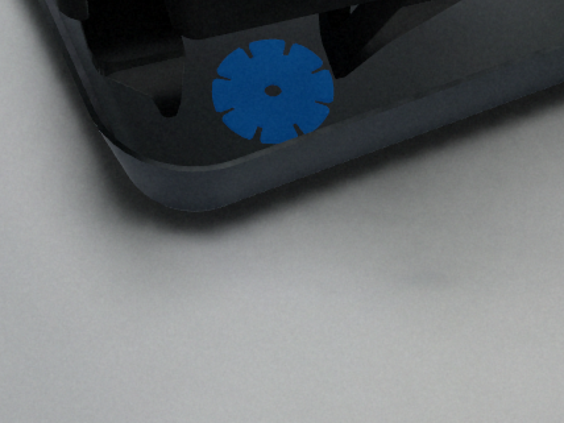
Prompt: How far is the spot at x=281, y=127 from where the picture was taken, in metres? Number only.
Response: 0.488

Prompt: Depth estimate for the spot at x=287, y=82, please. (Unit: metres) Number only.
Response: 0.495

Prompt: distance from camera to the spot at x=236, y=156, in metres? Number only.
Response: 0.486

